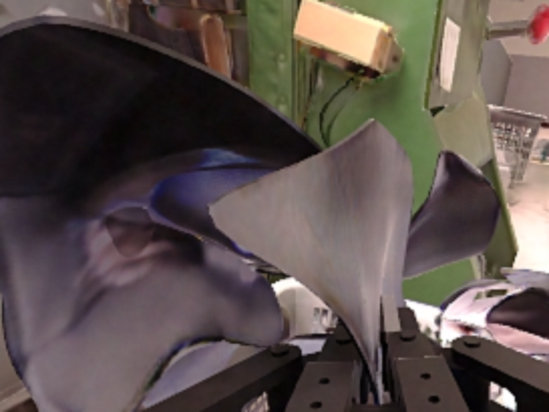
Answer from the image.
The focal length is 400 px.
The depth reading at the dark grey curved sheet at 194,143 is 5.0 inches.
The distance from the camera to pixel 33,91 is 4.6 inches.
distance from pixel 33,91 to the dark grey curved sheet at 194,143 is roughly 1.3 inches
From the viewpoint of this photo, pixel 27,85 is 4.5 inches away.
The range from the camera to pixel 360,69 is 20.8 inches.
